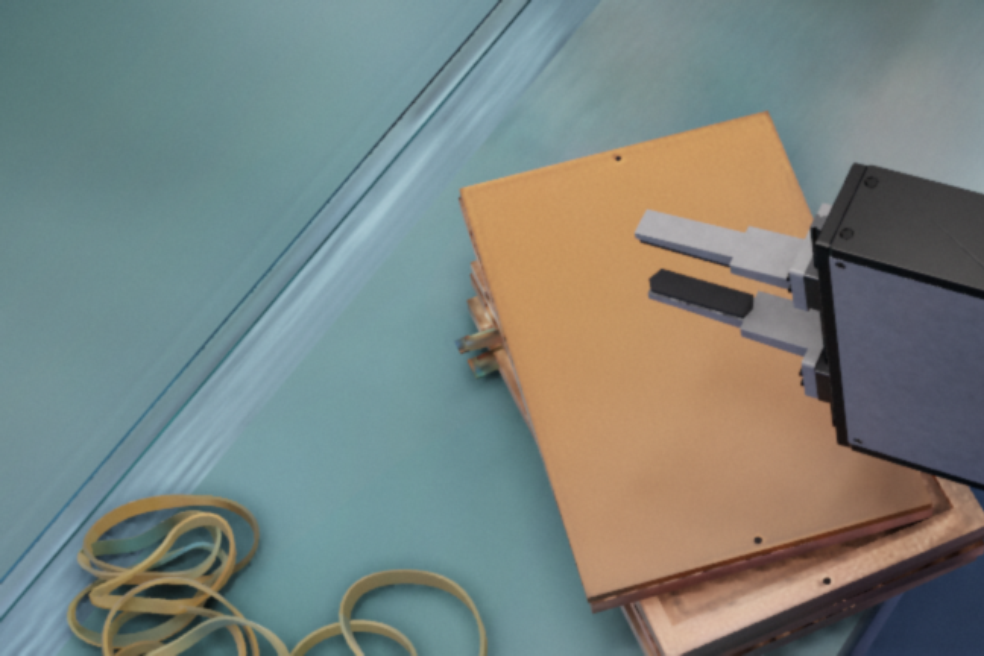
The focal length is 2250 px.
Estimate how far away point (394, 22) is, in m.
1.323
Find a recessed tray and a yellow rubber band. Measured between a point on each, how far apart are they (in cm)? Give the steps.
Recessed tray: at (881, 526), depth ≈ 106.6 cm
Yellow rubber band: at (173, 647), depth ≈ 108.2 cm
Gap across the image ≈ 34.4 cm
Depth gap = 108.2 − 106.6 = 1.6 cm
Distance = √(gap across the image² + depth gap²) = √(34.4² + 1.6²) = 34.4 cm
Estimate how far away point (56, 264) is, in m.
1.239
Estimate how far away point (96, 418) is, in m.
1.184
